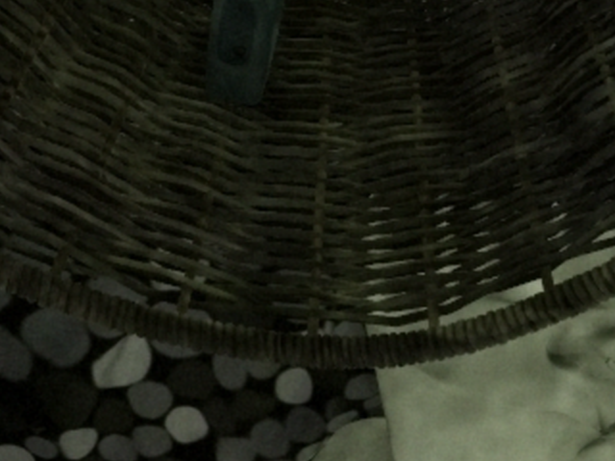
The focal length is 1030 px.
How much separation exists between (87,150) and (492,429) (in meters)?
0.30

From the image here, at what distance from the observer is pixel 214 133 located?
0.33m

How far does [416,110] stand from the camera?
0.34m

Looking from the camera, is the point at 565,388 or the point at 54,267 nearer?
the point at 54,267

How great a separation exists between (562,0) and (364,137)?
7.9cm

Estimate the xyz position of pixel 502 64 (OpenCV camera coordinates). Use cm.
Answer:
(6.4, -5.4, 33.6)

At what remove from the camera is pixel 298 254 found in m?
0.31

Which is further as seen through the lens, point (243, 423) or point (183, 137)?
point (243, 423)

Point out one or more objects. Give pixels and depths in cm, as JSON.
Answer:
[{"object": "wicker basket", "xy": [408, 160], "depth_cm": 32.2}]

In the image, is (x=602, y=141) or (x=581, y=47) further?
(x=581, y=47)

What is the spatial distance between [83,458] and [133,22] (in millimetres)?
411

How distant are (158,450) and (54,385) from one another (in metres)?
0.09

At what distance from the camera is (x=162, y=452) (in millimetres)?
684

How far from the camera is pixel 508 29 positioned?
347 millimetres

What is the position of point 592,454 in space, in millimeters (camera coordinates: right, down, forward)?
(147, 115, 522)

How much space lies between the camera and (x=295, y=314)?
0.29m

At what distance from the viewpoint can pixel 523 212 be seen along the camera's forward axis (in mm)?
298

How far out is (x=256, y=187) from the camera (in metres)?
0.32
